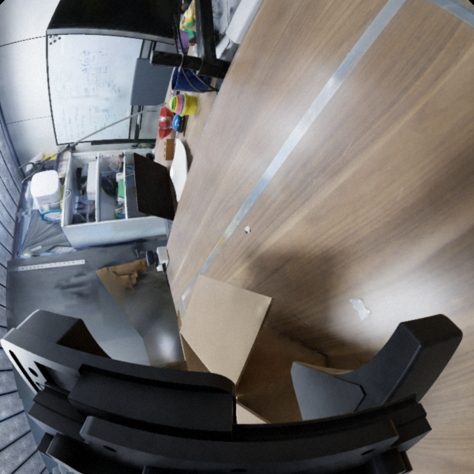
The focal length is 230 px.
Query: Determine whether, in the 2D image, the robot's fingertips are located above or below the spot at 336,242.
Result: below
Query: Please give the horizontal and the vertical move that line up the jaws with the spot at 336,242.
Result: right 10.4 centimeters / up 5.0 centimeters
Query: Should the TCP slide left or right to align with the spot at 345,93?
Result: right
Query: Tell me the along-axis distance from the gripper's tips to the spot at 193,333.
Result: 15.1 centimeters
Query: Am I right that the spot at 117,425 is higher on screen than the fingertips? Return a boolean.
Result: false
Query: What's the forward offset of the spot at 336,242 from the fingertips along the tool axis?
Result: 11.7 centimeters
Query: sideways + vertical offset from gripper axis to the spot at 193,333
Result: left 7.0 centimeters / down 10.7 centimeters
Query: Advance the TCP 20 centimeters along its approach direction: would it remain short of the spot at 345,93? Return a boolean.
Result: false
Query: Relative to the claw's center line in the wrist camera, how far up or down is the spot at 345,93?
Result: up 21.1 centimeters
